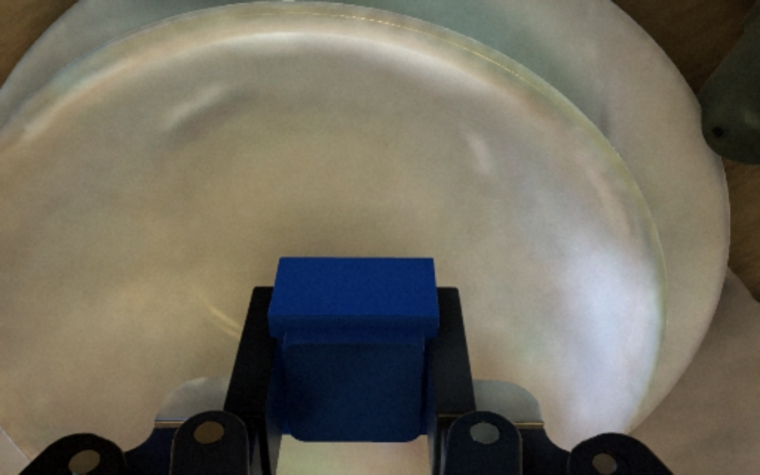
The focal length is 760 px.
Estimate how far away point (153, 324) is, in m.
0.188
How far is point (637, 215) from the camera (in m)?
0.133
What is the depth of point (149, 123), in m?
0.157
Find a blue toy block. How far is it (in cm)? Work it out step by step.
Position in the image: (354, 379)
Edge pixels: (353, 257), (353, 441)
Apparent size = 441 - 257 = 184 px
Actual size: about 3.7 cm
Distance from the camera = focal length * actual size / apparent size = 760 * 3.7 / 184 = 15.3 cm
